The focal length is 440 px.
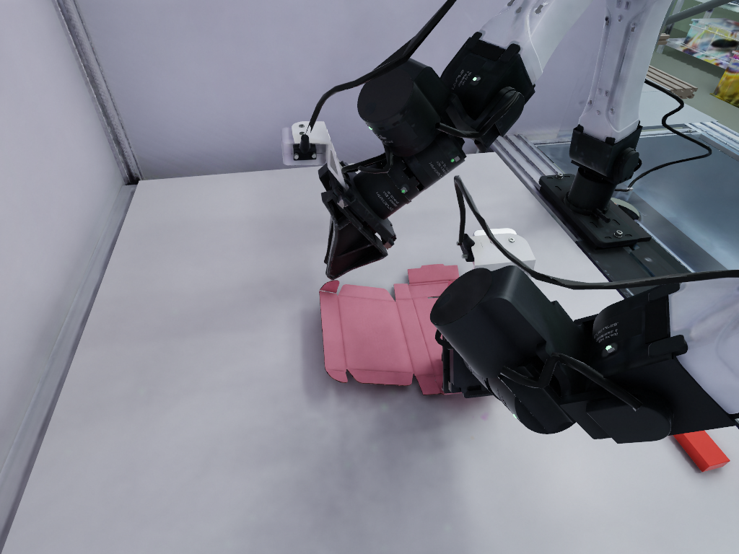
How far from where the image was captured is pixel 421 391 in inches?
18.72

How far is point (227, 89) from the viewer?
0.80 meters

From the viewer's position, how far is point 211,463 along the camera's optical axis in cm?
42.1

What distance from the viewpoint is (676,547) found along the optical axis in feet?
1.23

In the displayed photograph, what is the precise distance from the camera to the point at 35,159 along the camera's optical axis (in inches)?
21.49

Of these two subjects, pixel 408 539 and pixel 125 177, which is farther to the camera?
pixel 125 177

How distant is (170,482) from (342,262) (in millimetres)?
278

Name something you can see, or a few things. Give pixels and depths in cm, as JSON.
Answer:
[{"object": "red block", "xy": [706, 461], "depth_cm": 41.6}]

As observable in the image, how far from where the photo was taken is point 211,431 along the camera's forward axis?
0.45 meters

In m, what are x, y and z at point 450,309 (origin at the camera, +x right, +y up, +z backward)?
(0.057, -0.023, -0.304)

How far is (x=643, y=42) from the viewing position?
51.3 centimetres

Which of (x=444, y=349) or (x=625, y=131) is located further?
(x=625, y=131)

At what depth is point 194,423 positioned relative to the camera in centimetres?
45.1

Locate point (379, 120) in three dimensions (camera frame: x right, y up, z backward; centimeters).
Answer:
(0.9, 13.3, -37.1)

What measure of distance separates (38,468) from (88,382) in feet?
0.31

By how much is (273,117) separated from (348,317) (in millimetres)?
508

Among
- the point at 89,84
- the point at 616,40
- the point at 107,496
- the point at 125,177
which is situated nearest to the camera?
the point at 107,496

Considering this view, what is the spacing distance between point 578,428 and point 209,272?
1.655ft
